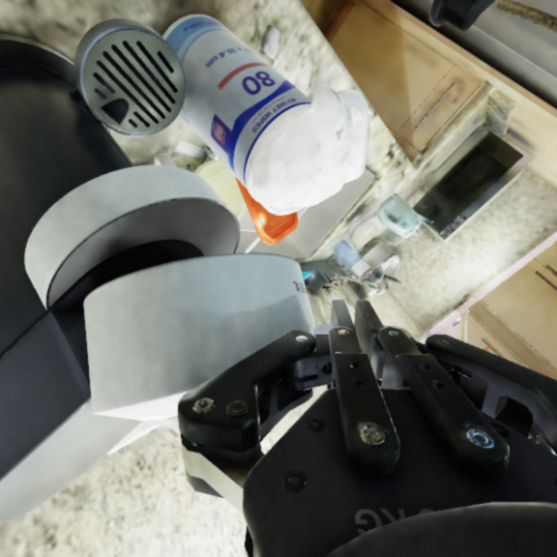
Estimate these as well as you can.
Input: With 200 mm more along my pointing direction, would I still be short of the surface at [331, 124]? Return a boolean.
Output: False
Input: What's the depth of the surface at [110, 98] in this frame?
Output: Somewhere near 251 mm.
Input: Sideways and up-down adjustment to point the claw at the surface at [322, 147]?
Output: Just 10 mm to the left and 98 mm up.
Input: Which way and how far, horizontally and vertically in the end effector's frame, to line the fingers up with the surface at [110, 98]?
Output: The sideways and vertical offset from the gripper's axis to the surface at [110, 98] is 188 mm to the left and 140 mm up.
